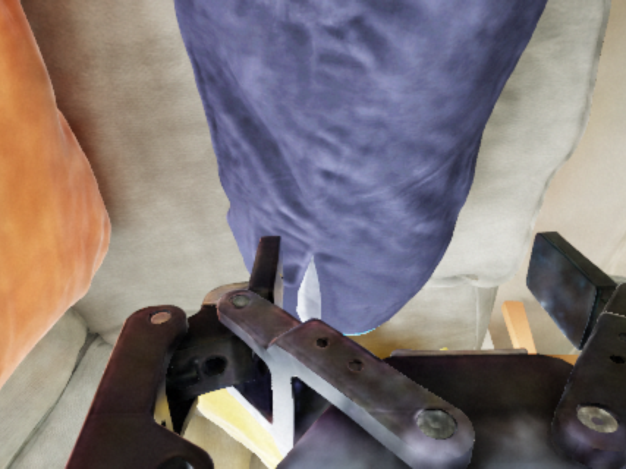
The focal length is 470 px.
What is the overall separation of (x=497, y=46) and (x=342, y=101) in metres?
0.072

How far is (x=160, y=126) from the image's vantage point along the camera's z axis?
1.261 ft

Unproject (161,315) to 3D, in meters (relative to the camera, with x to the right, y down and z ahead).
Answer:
(-0.035, 0.019, 0.110)

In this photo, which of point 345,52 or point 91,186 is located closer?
point 345,52

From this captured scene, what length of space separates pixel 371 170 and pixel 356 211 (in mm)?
39

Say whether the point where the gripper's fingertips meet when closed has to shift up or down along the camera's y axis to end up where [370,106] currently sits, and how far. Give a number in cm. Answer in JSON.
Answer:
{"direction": "up", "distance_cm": 5.9}

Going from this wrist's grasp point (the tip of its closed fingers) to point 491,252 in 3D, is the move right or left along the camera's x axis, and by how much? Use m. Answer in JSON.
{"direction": "right", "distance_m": 0.179}

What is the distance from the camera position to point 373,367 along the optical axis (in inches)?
3.41

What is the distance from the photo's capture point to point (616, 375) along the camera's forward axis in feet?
0.272

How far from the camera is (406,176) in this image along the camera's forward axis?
0.842 feet

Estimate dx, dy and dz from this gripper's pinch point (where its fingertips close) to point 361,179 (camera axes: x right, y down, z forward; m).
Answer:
(-0.006, -0.032, 0.077)

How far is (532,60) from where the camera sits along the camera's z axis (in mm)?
343

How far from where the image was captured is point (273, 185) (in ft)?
0.899

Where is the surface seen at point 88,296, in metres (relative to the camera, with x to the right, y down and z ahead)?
(-0.274, 0.076, 0.576)

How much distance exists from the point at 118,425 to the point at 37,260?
0.264 meters

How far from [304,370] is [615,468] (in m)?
0.052

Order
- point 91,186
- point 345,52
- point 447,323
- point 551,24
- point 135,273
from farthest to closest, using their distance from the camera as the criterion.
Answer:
point 447,323 > point 135,273 > point 91,186 > point 551,24 > point 345,52

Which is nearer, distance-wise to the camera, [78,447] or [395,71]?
[78,447]

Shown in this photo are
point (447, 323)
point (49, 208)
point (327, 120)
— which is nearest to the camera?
point (327, 120)

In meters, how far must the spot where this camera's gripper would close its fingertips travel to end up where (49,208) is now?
0.238

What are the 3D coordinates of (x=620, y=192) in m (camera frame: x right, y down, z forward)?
(0.807, -0.109, 1.216)

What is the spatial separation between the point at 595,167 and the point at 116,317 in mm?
1120

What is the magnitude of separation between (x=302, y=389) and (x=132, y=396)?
0.108ft

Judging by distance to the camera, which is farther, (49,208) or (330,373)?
(49,208)

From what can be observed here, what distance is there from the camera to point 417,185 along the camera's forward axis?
10.55 inches

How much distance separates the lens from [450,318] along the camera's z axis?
0.705 m

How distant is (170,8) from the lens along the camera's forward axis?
1.023 ft
